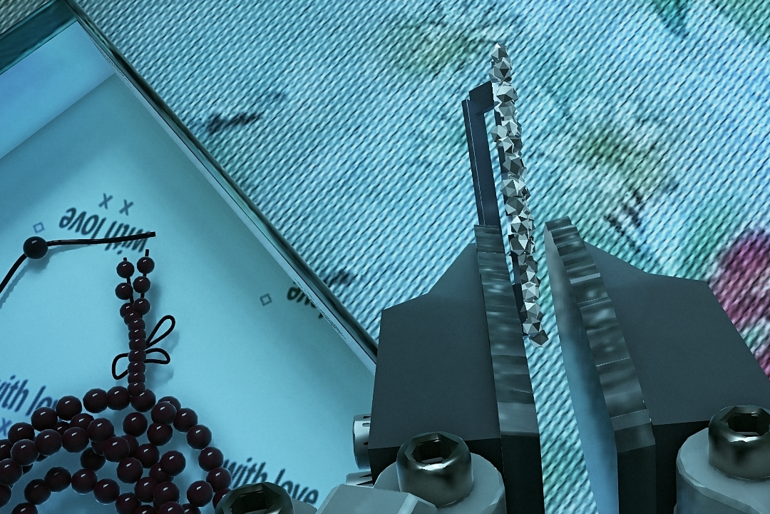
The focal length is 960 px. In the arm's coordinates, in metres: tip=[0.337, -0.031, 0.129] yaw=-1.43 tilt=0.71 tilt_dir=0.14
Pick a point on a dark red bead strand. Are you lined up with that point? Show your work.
Dark red bead strand: pixel (163, 495)
Going straight down, the gripper lands at: (510, 368)
Offset right in the image ≈ -0.077 m
Offset up in the image ≈ -0.022 m
Image right, in the arm's axes = (cos(yaw), sin(yaw)) = (cos(-1.43), sin(-1.43)) = (0.140, -0.990)
Image up, in the arm's axes = (-sin(yaw), cos(yaw)) = (0.990, 0.140)
Move = offset right * image right + offset up * image up = -0.077 * (0.140, -0.990) + (-0.022) * (0.990, 0.140) = (-0.033, 0.073) m
Target = tip + move = (0.337, -0.031) + (-0.033, 0.073) = (0.304, 0.042) m
Distance to move = sqrt((-0.033)^2 + 0.073^2) = 0.080 m
Lined up (within 0.02 m)? 0.080 >= 0.02, so no
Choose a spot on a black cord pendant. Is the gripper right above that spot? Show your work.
Black cord pendant: pixel (40, 247)
Going straight down, the gripper lands at: (510, 368)
Offset right in the image ≈ -0.109 m
Offset up in the image ≈ 0.039 m
Image right, in the arm's axes = (cos(yaw), sin(yaw)) = (cos(-1.43), sin(-1.43)) = (0.140, -0.990)
Image up, in the arm's axes = (-sin(yaw), cos(yaw)) = (0.990, 0.140)
Move = offset right * image right + offset up * image up = -0.109 * (0.140, -0.990) + 0.039 * (0.990, 0.140) = (0.023, 0.113) m
Target = tip + move = (0.337, -0.031) + (0.023, 0.113) = (0.360, 0.082) m
Distance to move = sqrt(0.023^2 + 0.113^2) = 0.115 m
Lined up (within 0.02 m)? 0.115 >= 0.02, so no
